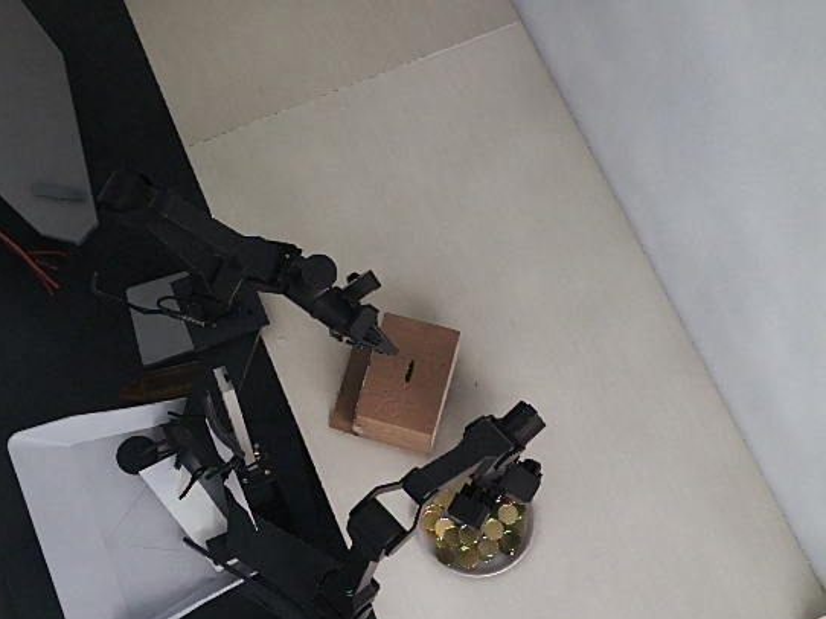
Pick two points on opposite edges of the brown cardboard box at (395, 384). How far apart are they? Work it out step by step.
Actual span ~ 21.9 cm
Endpoints: (379, 441), (414, 318)
Apparent span = sqrt((414 - 379)**2 + (441 - 318)**2) = 128 px
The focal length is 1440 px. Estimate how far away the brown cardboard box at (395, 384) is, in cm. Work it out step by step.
Depth = focal length * actual span / apparent span = 1440 * 21.9 / 128 = 246.4 cm
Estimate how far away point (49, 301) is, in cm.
342.5
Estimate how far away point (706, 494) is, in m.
2.431
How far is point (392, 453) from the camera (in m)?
2.481
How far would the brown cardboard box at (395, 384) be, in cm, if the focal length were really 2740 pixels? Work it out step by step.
Depth = focal length * actual span / apparent span = 2740 * 21.9 / 128 = 468.8 cm
